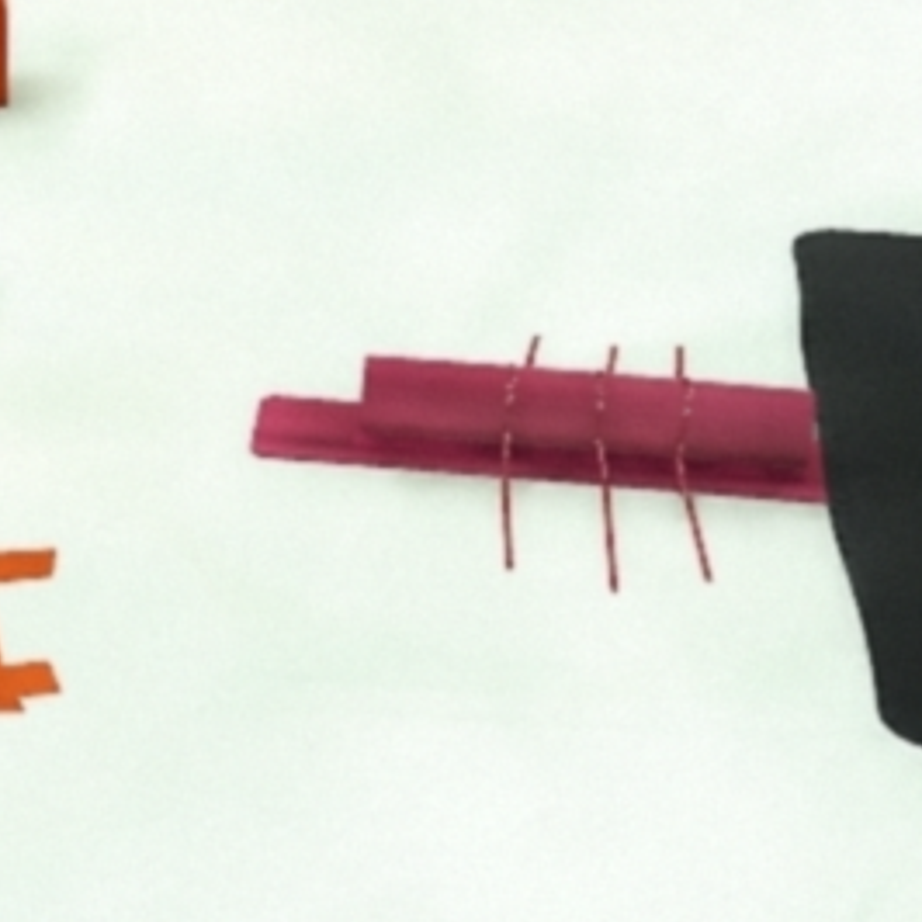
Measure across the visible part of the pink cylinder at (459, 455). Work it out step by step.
Real size ~ 19.3 cm
Endpoints: (249, 440), (824, 482)
Size in the image = sqrt((824 - 249)**2 + (482 - 440)**2) = 577 px
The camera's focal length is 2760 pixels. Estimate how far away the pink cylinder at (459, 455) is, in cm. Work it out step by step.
Depth = focal length * real size / size in the image = 2760 * 19.3 / 577 = 92.3 cm
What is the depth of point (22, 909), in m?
0.714
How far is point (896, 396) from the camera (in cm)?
97.9
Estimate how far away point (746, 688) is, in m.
0.816
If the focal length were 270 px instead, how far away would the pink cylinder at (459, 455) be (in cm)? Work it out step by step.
Depth = focal length * real size / size in the image = 270 * 19.3 / 577 = 9.0 cm
